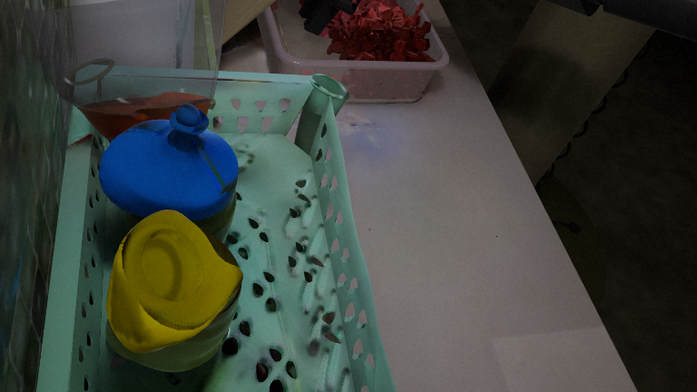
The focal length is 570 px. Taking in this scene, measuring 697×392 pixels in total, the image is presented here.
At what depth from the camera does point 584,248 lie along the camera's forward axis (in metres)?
1.250

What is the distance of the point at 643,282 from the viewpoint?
172.5cm

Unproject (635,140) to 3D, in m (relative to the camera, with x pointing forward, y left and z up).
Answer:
(2.180, -1.100, 0.214)

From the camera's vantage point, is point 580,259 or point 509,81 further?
point 580,259

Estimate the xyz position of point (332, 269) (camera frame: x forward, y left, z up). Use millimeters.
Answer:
(377, 11, -49)

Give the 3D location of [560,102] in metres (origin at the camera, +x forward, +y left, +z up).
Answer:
(0.829, -0.309, 0.137)

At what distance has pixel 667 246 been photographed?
1852 millimetres

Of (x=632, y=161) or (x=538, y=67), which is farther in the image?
(x=632, y=161)

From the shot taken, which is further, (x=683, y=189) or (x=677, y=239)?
(x=683, y=189)

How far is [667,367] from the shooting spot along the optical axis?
1551 mm

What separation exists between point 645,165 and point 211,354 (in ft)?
7.033

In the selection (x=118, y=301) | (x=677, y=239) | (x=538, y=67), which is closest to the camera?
(x=118, y=301)

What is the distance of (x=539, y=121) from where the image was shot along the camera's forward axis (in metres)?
0.862

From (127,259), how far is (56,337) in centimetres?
6.4

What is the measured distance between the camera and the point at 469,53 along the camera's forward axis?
227.1 cm

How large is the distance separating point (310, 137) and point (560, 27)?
476 mm

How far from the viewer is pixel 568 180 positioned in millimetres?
1937

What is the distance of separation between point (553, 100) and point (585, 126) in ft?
0.719

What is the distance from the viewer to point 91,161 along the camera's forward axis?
345 mm

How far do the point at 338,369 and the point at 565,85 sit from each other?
0.624 m

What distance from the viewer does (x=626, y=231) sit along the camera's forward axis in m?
1.847

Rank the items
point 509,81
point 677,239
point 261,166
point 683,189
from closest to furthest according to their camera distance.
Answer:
1. point 261,166
2. point 509,81
3. point 677,239
4. point 683,189

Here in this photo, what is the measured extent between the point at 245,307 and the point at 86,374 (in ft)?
0.310
